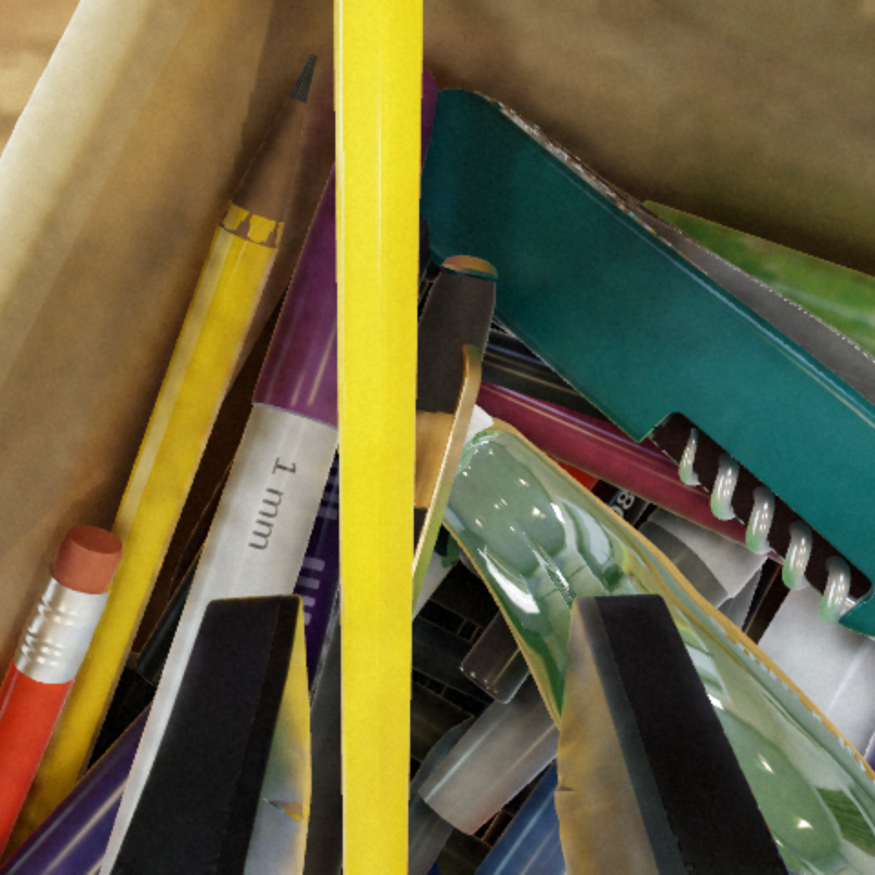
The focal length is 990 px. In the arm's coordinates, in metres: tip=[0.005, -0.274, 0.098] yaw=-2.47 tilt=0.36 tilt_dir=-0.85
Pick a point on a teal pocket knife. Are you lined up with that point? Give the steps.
Teal pocket knife: pixel (755, 418)
Going straight down, the gripper lands at: (432, 568)
Error right in the image ≈ 0.036 m
Error up in the image ≈ 0.021 m
Image right, in the arm's axes = (cos(yaw), sin(yaw)) = (cos(-2.47), sin(-2.47)) = (-0.783, -0.622)
Image up, in the arm's axes = (-sin(yaw), cos(yaw)) = (0.622, -0.783)
Move = error right × image right + error up × image up = 0.036 × (-0.783, -0.622) + 0.021 × (0.622, -0.783) = (-0.015, -0.039) m
New position = tip + move = (0.005, -0.274) + (-0.015, -0.039) = (-0.010, -0.313) m
Distance to move = √((-0.015)² + (-0.039)²) = 0.042 m
Lined up (within 0.02 m)? 0.042 ≥ 0.02, so no
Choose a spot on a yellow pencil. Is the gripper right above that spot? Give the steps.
Yellow pencil: pixel (376, 26)
Going straight down, the gripper lands at: (432, 568)
Error right in the image ≈ -0.005 m
Error up in the image ≈ 0.053 m
Image right, in the arm's axes = (cos(yaw), sin(yaw)) = (cos(-2.47), sin(-2.47)) = (-0.783, -0.622)
Image up, in the arm's axes = (-sin(yaw), cos(yaw)) = (0.622, -0.783)
Move = error right × image right + error up × image up = -0.005 × (-0.783, -0.622) + 0.053 × (0.622, -0.783) = (0.037, -0.038) m
New position = tip + move = (0.005, -0.274) + (0.037, -0.038) = (0.042, -0.312) m
Distance to move = √(0.037² + (-0.038)²) = 0.053 m
Lined up (within 0.02 m)? 0.053 ≥ 0.02, so no
